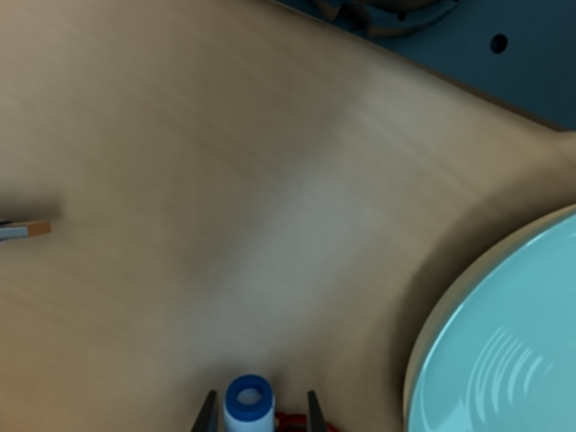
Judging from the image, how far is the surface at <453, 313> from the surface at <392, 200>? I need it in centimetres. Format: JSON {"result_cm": 4.6}
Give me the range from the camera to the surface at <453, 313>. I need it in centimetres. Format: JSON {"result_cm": 10.2}
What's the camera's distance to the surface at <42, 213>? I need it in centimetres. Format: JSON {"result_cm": 11.2}
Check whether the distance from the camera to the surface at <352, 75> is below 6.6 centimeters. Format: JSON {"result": false}
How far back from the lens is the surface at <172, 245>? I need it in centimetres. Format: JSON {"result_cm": 11.8}
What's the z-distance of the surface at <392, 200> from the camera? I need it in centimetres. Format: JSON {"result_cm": 11.8}
